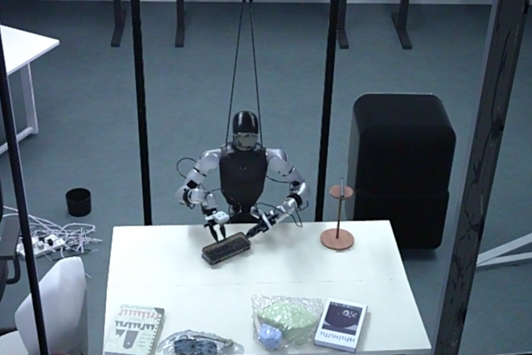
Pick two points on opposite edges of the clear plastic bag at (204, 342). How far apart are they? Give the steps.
True size ~ 26.2 cm
Opposite edges: (160, 342), (234, 342)
Size in the image = 234 - 160 = 74 px
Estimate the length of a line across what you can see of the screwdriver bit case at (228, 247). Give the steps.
True size ~ 21.4 cm
Opposite edges: (202, 259), (248, 239)
Size in the image = sqrt((248 - 202)**2 + (259 - 239)**2) = 50 px
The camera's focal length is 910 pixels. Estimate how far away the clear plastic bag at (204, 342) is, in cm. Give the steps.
Distance = focal length * true size / size in the image = 910 * 26.2 / 74 = 322.2 cm
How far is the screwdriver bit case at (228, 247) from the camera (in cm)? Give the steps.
Distance = focal length * true size / size in the image = 910 * 21.4 / 50 = 389.5 cm
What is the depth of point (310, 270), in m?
3.673
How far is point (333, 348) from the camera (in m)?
3.308
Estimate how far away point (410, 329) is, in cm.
339.9
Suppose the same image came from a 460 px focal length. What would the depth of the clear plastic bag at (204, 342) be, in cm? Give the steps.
Distance = focal length * true size / size in the image = 460 * 26.2 / 74 = 162.9 cm
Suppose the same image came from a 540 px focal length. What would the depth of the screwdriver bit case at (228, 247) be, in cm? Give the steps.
Distance = focal length * true size / size in the image = 540 * 21.4 / 50 = 231.1 cm
